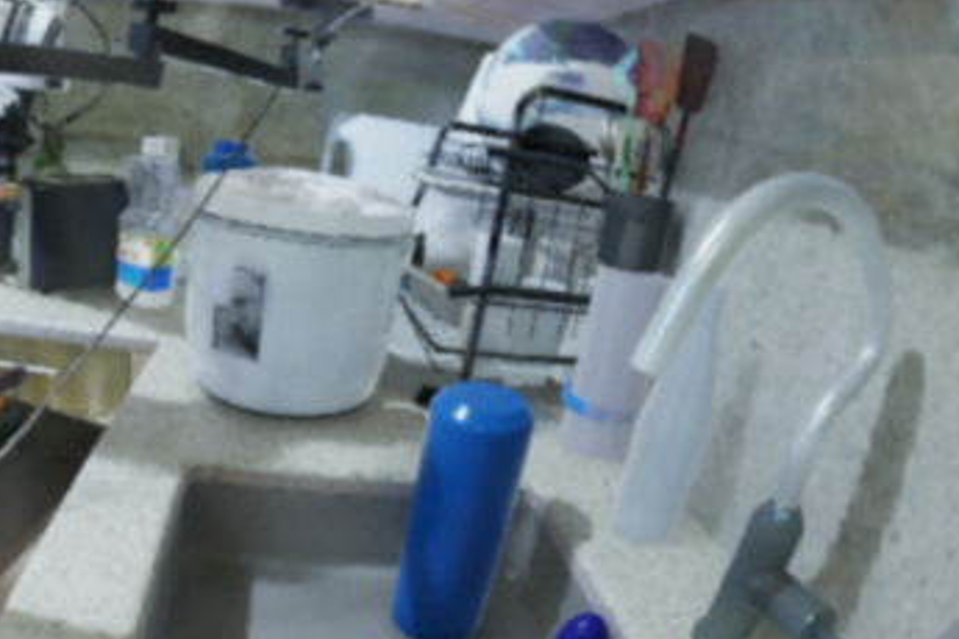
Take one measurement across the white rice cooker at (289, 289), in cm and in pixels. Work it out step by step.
True size ~ 28.5 cm
Opposite edges: (259, 413), (318, 172)
Apparent size = sqrt((318 - 259)**2 + (413 - 172)**2) = 248 px
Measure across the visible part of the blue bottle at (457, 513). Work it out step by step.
True size ~ 8.8 cm
Opposite edges: (411, 502), (508, 526)
Apparent size = sqrt((508 - 411)**2 + (526 - 502)**2) = 100 px
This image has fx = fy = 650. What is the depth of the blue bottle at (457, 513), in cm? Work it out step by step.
Depth = focal length * true size / apparent size = 650 * 8.8 / 100 = 57.2 cm
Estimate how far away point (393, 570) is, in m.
0.679
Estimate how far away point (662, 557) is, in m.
0.551
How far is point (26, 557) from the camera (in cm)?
101.9
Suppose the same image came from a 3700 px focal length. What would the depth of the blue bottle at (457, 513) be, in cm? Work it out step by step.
Depth = focal length * true size / apparent size = 3700 * 8.8 / 100 = 325.6 cm
